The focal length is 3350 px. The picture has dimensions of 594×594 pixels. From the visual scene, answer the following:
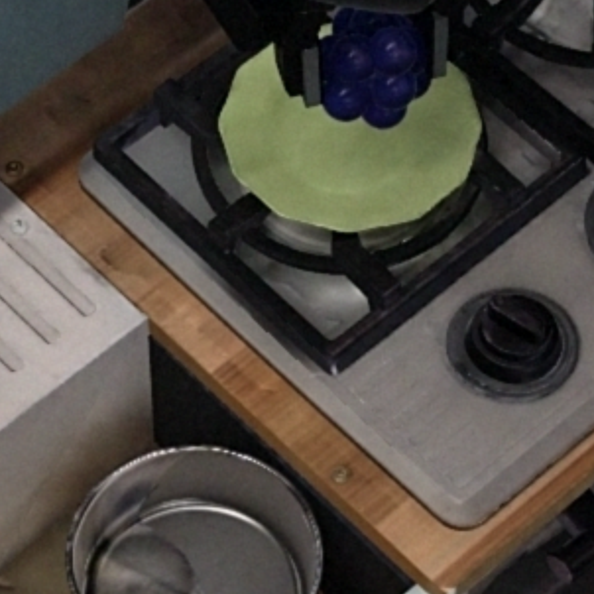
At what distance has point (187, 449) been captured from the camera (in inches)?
49.53

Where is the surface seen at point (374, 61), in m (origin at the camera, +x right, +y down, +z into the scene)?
(0.028, -0.084, 1.197)

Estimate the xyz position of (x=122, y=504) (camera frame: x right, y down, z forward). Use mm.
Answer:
(-66, 78, 1268)

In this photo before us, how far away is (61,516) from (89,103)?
0.164 m

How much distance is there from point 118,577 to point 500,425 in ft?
0.514

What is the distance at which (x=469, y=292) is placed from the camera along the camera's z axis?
4.145 ft

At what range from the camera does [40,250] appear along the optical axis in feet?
4.227

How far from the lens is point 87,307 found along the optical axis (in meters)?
1.273

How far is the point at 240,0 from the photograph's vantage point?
1.148m

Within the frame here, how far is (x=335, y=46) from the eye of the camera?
3.940 ft

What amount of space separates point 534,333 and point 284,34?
0.150 metres

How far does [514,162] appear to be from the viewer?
51.04 inches

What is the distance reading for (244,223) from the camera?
125.8 centimetres

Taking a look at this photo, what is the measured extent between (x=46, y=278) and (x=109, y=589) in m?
0.121

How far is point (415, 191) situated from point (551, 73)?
97mm

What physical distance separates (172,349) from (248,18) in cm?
16.7

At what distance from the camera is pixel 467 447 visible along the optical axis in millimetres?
1227

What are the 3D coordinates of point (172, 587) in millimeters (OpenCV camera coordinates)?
(-47, 109, 1262)
